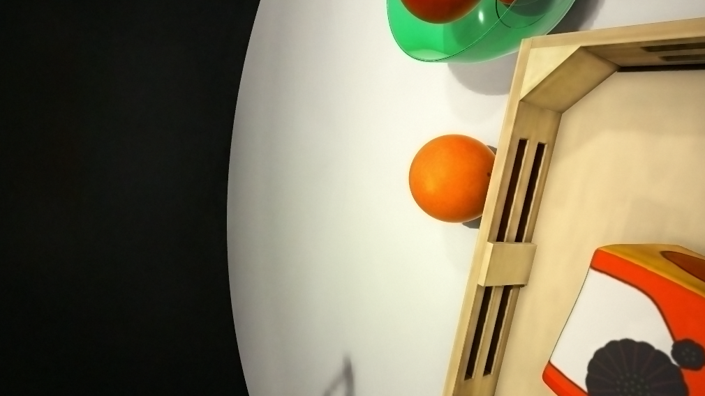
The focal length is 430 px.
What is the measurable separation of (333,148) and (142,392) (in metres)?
0.860

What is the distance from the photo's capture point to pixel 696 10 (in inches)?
9.61

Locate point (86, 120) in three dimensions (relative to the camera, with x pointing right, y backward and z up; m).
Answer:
(-0.570, -0.929, 0.166)

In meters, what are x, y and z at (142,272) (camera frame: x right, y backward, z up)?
(-0.494, -1.021, -0.175)

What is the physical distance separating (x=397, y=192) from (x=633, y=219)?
0.769ft

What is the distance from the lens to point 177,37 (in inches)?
39.68

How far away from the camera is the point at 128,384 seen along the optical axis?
103.0 cm

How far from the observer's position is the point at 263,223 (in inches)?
30.48

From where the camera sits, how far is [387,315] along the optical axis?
459mm

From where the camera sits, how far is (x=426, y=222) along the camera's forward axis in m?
0.419

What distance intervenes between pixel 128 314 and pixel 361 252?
765 millimetres

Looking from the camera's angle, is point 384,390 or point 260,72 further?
point 260,72

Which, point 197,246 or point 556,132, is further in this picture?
point 197,246

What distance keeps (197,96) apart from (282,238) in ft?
1.745

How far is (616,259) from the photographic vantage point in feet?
0.634

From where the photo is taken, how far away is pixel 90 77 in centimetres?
92.5

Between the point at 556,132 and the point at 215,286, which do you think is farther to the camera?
the point at 215,286

